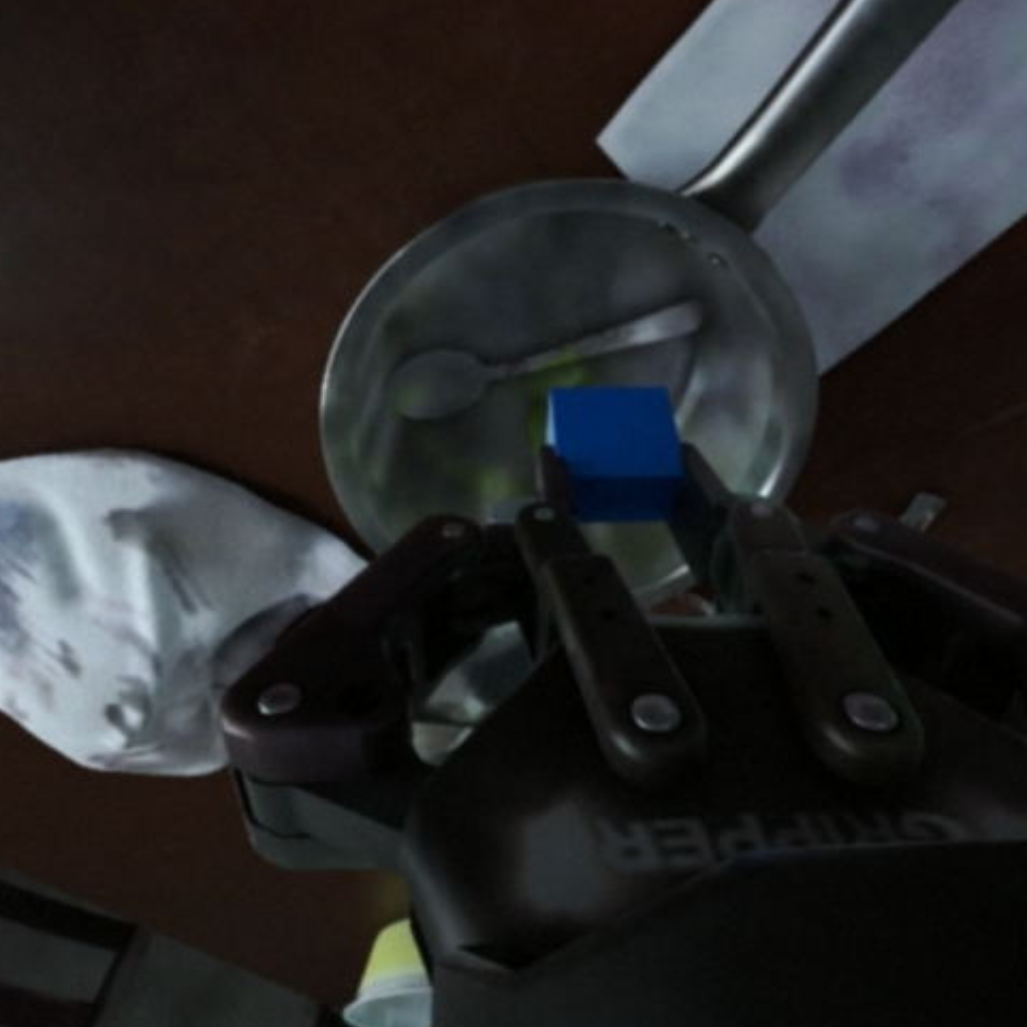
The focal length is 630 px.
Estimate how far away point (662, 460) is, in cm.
15.5
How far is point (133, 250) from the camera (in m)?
0.235
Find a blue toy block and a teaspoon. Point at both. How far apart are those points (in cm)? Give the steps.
Blue toy block: pixel (643, 453), depth ≈ 15.7 cm
Teaspoon: pixel (408, 393), depth ≈ 26.2 cm
Offset in the image plane ≈ 8.3 cm
Depth offset = 26.2 - 15.7 = 10.5 cm
Total distance = sqrt(offset in the image plane^2 + depth offset^2) = sqrt(8.3^2 + 10.5^2) = 13.4 cm
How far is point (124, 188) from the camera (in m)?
0.223
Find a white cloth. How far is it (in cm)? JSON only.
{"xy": [50, 605], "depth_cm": 29.0}
